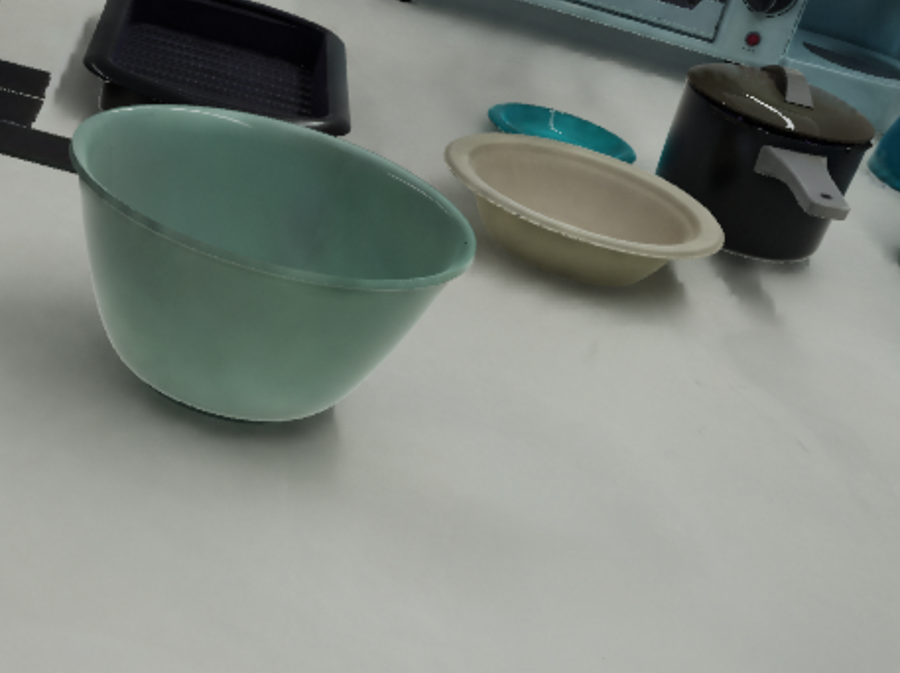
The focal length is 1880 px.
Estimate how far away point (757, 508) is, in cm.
80.9
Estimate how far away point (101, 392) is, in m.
0.750
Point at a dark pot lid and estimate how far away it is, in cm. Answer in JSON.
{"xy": [818, 115], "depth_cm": 108.0}
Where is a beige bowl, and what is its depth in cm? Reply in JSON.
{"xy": [558, 187], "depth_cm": 108.6}
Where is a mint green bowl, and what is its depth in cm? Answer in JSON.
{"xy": [290, 294], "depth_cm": 68.5}
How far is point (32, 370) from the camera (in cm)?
75.2
